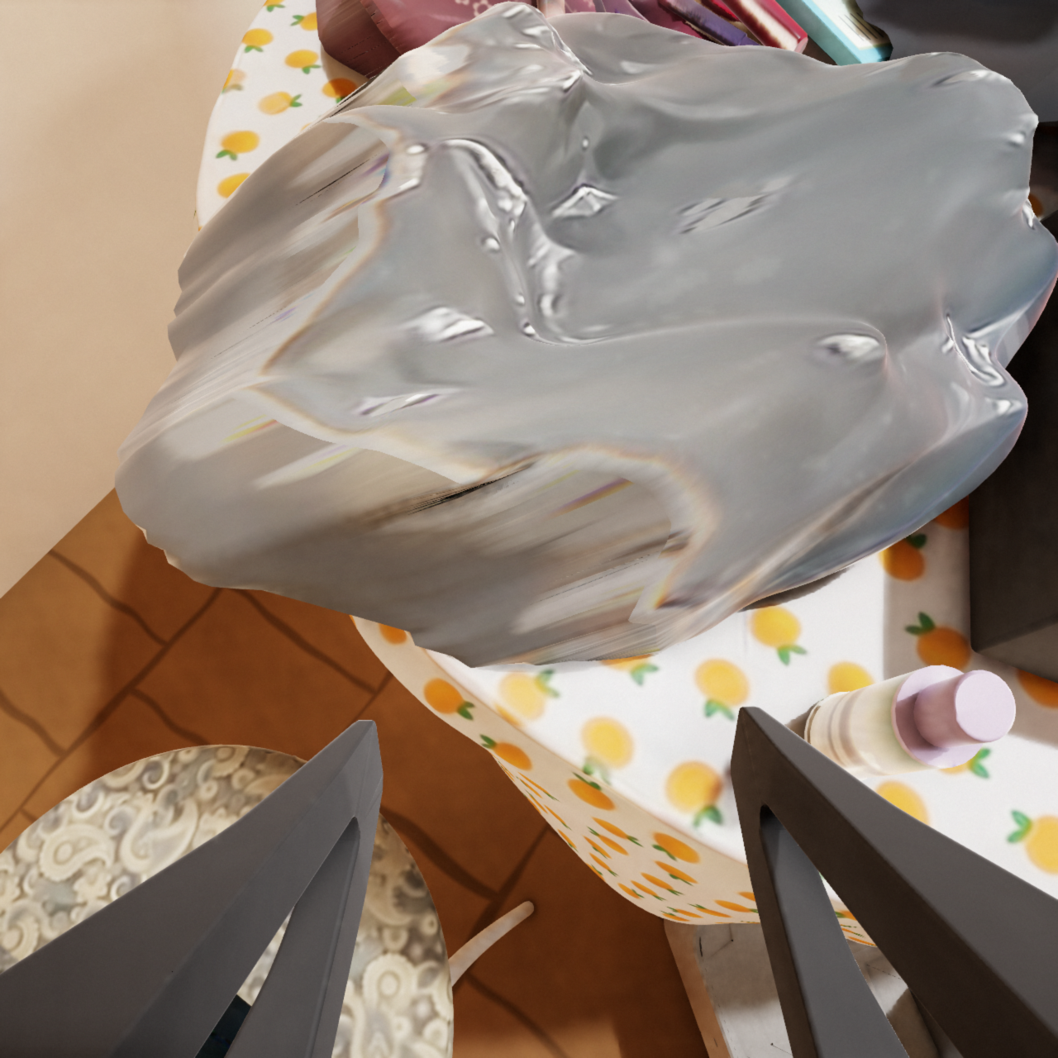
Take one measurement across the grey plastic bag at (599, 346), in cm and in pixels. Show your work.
Physical size ≈ 31.5 cm
Endpoints: (179, 297), (1026, 396)
Apparent size = √((1026 − 179)² + (396 − 297)²) = 853 px
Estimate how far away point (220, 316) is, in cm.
27.7
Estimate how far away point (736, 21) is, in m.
0.367
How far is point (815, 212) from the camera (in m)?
0.221
